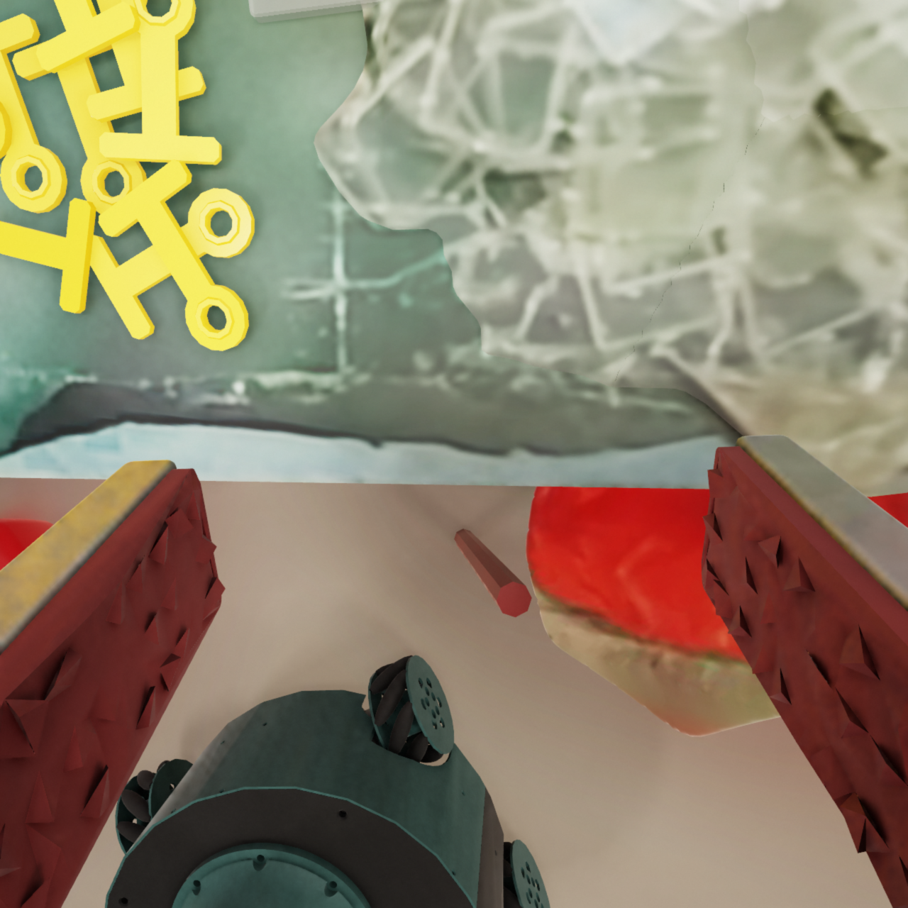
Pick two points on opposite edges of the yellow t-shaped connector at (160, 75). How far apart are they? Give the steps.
Physical span ≈ 4.0 cm
Opposite edges: (160, 17), (160, 162)
Span in pixels = 162 − 17 = 145 px
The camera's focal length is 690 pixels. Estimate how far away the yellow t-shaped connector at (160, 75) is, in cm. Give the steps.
Distance from the camera = focal length × physical span / span in pixels = 690 × 4.0 / 145 = 19.0 cm
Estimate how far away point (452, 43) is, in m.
0.188
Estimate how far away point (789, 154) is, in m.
0.187
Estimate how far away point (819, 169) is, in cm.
18.8
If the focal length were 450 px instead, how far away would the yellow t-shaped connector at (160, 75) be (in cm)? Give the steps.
Distance from the camera = focal length × physical span / span in pixels = 450 × 4.0 / 145 = 12.4 cm
